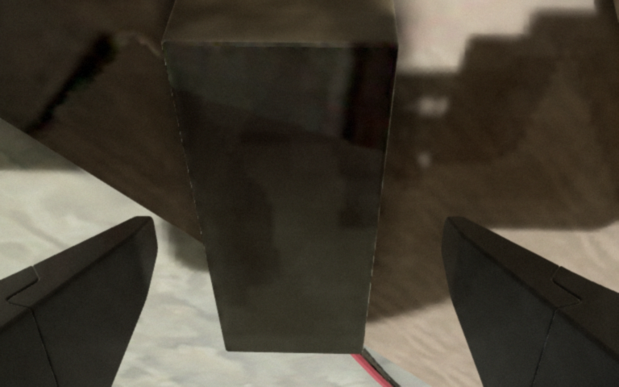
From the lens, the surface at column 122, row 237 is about 12.5cm away.
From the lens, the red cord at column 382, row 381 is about 26.7cm away.
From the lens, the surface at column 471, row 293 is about 12.5cm away.
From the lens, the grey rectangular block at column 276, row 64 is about 10.9cm away.
